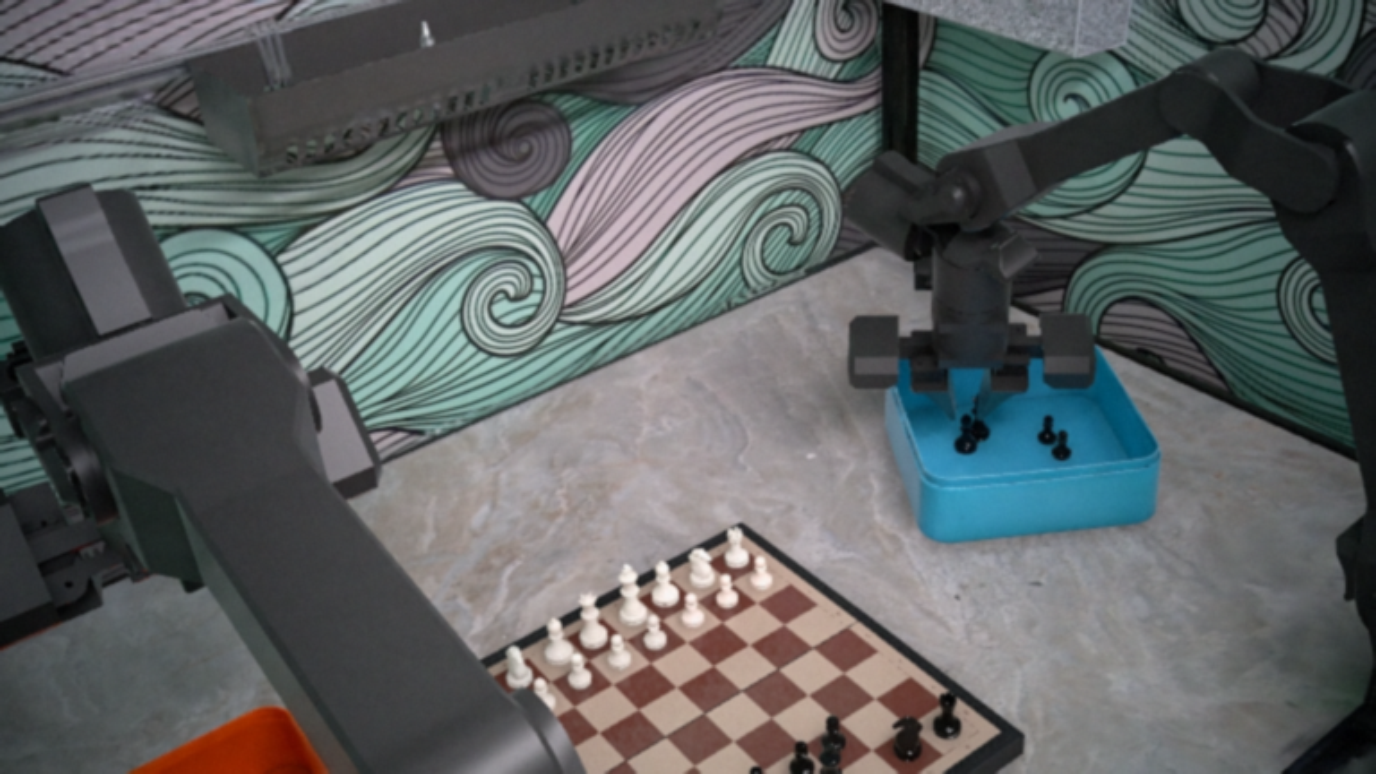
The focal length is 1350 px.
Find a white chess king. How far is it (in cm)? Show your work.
Location: (638, 615)
Endpoints: (631, 568), (633, 625)
Span in the image = √((633 − 631)² + (625 − 568)²) = 57 px
Real span ≈ 4.3 cm
Distance = focal length × real span / span in the image = 1350 × 4.3 / 57 = 101.8 cm
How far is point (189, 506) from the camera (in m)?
0.382
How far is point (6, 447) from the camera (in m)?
1.039
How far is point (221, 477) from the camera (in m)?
0.390
